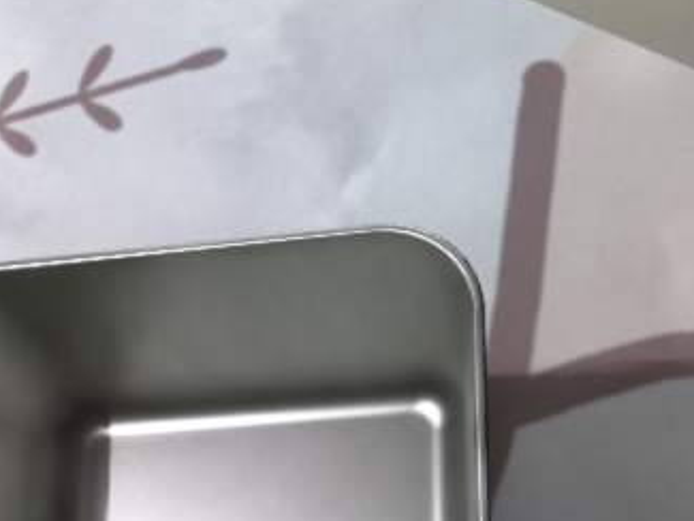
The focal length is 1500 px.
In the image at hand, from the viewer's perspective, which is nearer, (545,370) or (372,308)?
(372,308)

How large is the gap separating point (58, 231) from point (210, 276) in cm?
10.8

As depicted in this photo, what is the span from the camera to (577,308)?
31.0cm

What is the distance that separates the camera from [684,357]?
30.0 cm

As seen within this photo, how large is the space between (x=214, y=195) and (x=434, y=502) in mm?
107

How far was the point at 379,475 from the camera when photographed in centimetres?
27.0

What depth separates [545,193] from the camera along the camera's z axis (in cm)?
32.2

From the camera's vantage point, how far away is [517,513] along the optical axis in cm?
29.6

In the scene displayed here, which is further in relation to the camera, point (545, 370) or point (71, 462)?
point (545, 370)

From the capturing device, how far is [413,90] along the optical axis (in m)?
0.341

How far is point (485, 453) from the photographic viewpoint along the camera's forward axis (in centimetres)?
22.0

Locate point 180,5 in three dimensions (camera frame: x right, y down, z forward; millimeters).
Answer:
(-40, -62, 367)

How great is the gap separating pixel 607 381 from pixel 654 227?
3.5 cm

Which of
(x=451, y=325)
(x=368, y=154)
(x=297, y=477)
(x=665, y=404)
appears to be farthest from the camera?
(x=368, y=154)

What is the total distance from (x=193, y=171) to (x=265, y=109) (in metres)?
0.022

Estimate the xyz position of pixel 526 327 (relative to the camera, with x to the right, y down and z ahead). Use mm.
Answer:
(37, 14, 311)

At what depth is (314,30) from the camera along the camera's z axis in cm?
35.4

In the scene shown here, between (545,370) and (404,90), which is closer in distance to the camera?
(545,370)

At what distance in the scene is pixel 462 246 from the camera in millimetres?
322

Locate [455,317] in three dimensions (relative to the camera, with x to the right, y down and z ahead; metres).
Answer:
(0.018, 0.009, 0.247)

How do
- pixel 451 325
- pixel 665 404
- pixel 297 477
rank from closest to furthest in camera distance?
pixel 451 325, pixel 297 477, pixel 665 404

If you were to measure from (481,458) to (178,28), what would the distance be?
0.178m

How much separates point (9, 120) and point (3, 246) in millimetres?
34
